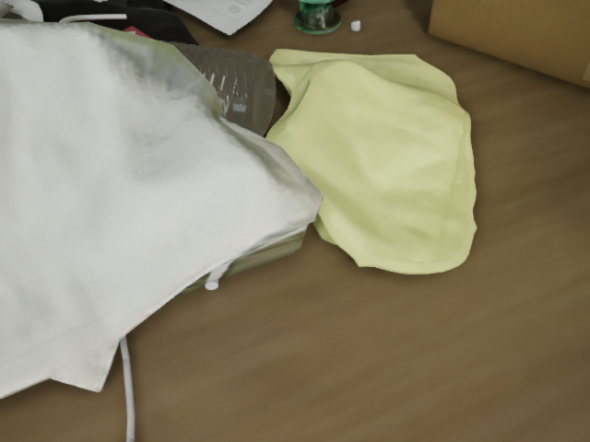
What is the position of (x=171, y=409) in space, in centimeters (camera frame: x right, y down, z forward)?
(-6.3, 9.6, 27.2)

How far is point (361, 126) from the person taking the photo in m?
0.362

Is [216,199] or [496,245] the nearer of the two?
[216,199]

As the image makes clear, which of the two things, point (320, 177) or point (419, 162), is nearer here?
point (320, 177)

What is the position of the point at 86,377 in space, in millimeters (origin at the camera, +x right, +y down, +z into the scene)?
(-109, 81, 279)

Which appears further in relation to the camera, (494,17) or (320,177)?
(494,17)

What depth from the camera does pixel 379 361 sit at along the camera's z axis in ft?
0.928

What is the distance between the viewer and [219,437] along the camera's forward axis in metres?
0.262

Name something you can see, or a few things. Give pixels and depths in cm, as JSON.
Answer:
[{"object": "yellow cloth", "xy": [384, 121], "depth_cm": 37.0}, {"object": "green spool", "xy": [312, 20], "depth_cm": 48.8}, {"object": "white cable", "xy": [124, 353], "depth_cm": 28.9}]

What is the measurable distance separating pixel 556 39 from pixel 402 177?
6.96 inches

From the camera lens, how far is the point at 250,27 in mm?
505

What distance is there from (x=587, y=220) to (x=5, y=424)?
352 millimetres

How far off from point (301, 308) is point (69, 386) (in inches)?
5.14

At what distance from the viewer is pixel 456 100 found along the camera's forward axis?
412mm

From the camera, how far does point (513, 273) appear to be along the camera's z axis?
31.4 centimetres

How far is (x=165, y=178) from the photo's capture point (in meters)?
0.283

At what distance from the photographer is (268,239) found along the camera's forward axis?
283 millimetres
